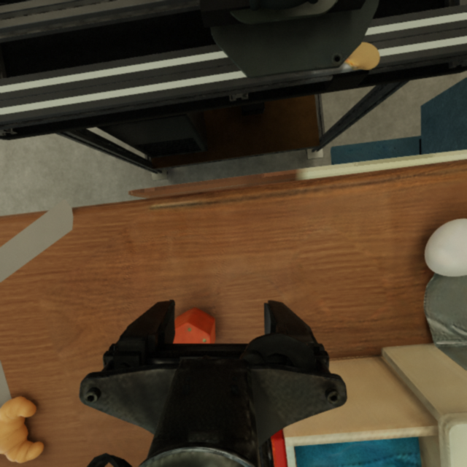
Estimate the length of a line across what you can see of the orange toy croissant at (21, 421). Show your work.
True span ~ 6.4 cm
Edge pixels: (21, 396), (21, 462)
Span in pixels = 462 - 396 = 66 px
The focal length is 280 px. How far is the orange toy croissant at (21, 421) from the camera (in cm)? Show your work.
Distance = focal length * true span / span in pixels = 280 * 6.4 / 66 = 27.2 cm
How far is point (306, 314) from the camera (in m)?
0.27
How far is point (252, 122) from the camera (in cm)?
75.5
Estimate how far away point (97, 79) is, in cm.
26.3
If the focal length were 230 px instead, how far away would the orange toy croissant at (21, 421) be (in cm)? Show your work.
Distance = focal length * true span / span in pixels = 230 * 6.4 / 66 = 22.3 cm
